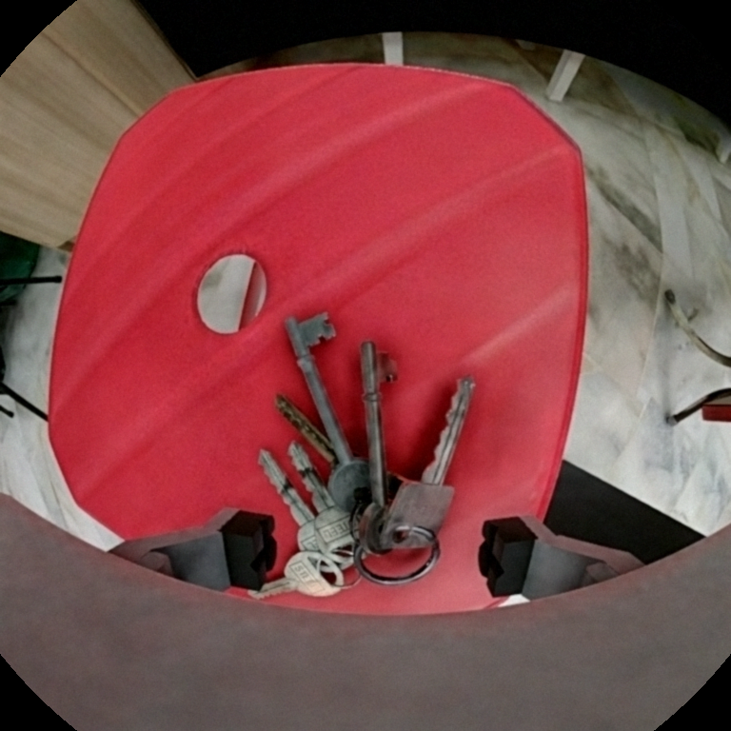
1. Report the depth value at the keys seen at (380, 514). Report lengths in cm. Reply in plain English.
Its depth is about 9.1 cm.
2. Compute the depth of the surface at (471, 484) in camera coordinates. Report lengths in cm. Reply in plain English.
Estimated at 10.3 cm.
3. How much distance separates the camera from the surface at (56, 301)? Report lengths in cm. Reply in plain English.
The surface at (56, 301) sits about 66.5 cm away.
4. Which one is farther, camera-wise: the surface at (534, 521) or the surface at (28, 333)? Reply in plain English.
That's the surface at (28, 333).
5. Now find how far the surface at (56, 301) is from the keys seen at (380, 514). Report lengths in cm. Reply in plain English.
Roughly 116.3 cm.
